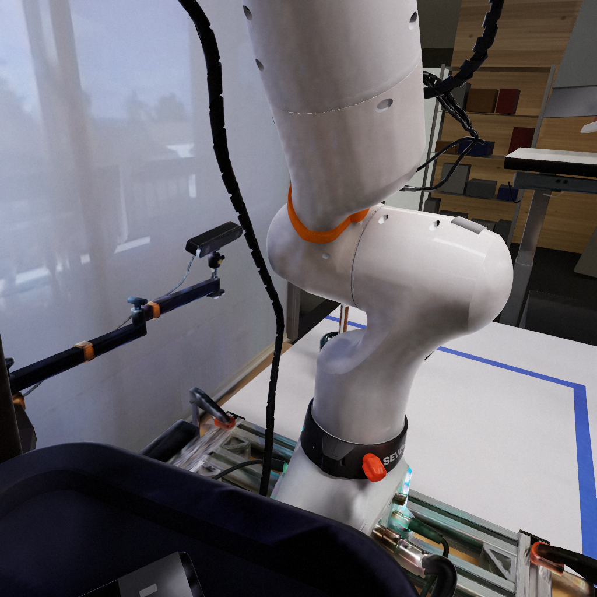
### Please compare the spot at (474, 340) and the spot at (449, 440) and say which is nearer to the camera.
spot at (449, 440)

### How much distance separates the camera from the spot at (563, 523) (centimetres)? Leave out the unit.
62.3

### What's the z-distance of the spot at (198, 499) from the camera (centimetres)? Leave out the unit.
35.7

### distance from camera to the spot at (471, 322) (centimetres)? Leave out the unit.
36.6

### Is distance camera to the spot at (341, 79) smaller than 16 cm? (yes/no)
No

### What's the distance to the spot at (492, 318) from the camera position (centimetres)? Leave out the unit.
37.6

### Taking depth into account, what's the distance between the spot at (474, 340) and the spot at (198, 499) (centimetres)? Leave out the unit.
94.9

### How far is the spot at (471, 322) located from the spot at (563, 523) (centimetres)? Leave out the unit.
46.5

